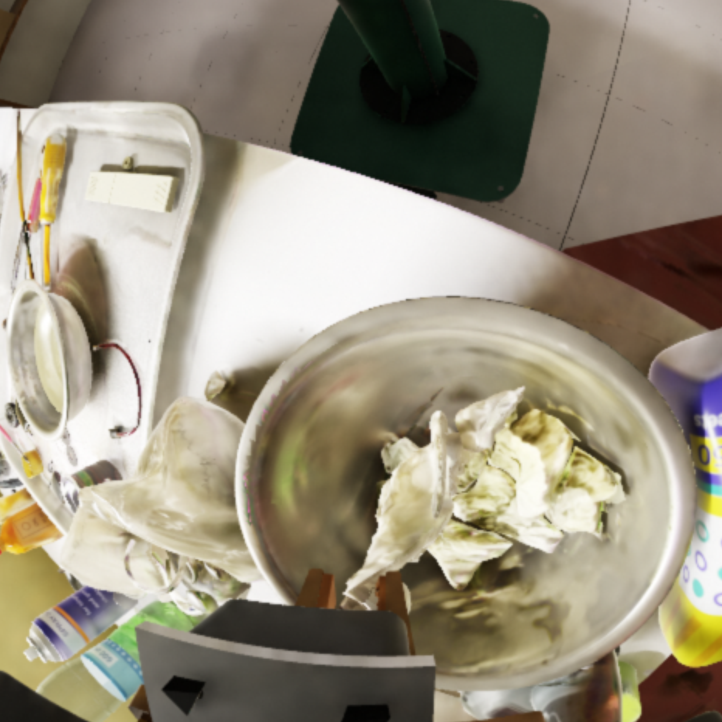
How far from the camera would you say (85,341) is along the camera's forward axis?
0.900ft

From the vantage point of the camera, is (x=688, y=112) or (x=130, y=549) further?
(x=688, y=112)

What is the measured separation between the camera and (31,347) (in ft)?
0.99

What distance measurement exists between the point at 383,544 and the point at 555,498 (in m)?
0.10

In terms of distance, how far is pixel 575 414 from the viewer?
16.1 centimetres

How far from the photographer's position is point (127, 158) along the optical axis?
24.0 centimetres

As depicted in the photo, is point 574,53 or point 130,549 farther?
point 574,53

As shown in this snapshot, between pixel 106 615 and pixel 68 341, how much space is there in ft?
0.98

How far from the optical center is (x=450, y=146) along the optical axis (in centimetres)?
66.5

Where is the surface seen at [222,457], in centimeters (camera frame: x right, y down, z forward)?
(-6.9, 4.8, 18.4)

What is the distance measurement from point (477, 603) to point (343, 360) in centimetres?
15.9

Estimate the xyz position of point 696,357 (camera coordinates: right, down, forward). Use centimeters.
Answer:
(13.8, 0.0, 12.1)

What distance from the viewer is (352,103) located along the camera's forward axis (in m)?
0.71

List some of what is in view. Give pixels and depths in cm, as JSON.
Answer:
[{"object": "round open container", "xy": [41, 394], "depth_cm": 30.5}, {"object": "yellow screwdriver", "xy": [53, 168], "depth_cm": 26.1}, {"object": "used tissue", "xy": [530, 436], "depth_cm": 16.5}]

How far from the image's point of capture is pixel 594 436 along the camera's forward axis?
15.6cm

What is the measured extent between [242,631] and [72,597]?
0.46 m

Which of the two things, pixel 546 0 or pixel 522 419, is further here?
pixel 546 0

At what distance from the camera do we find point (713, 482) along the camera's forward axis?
102mm
